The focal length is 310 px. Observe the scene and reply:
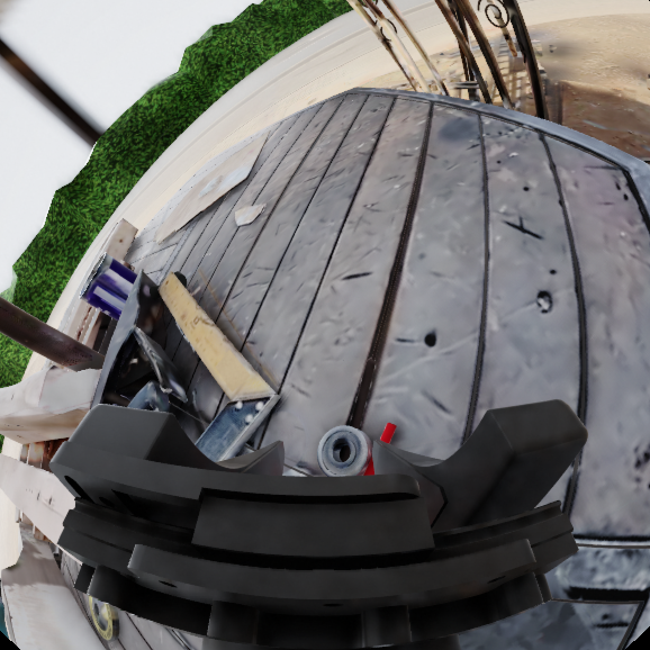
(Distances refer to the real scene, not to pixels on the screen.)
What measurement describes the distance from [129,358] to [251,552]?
0.42m

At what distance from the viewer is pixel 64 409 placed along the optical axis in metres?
0.32

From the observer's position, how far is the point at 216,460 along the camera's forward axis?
0.25 meters

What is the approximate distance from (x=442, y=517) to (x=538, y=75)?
1302 mm

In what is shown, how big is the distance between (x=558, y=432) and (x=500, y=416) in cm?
1.1

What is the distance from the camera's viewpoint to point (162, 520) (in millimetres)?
42

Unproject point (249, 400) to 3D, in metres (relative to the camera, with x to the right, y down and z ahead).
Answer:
(-0.067, 0.067, 0.265)

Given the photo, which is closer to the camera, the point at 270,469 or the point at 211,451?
the point at 270,469

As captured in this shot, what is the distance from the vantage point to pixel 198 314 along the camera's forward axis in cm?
36.1

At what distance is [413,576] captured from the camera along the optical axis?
2.5 cm

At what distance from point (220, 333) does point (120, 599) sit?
0.32 metres

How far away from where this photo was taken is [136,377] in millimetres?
339

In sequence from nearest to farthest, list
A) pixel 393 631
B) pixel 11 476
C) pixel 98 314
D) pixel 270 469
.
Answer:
pixel 393 631 < pixel 270 469 < pixel 11 476 < pixel 98 314

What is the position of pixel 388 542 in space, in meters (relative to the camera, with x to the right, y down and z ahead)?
(0.007, 0.026, 0.030)

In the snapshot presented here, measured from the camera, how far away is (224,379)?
299 mm

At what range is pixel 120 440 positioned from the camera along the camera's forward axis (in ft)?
0.14

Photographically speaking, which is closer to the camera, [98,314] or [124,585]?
[124,585]
